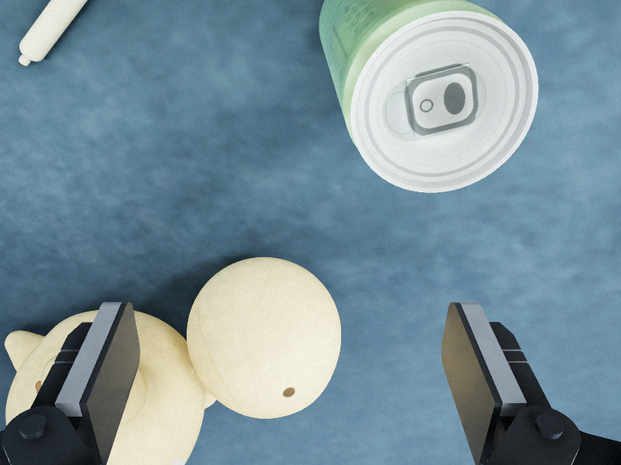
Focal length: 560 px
[request] What depth does the camera see the green drink can at (412,66) at?
[reply] The camera is 0.156 metres from the green drink can at (412,66).
[request] At what distance from the camera does the point at (546,408) appear?
[reply] It's about 0.115 metres away.
[request] Let me know the depth of the point at (502,200).
[reply] Approximately 0.343 metres.
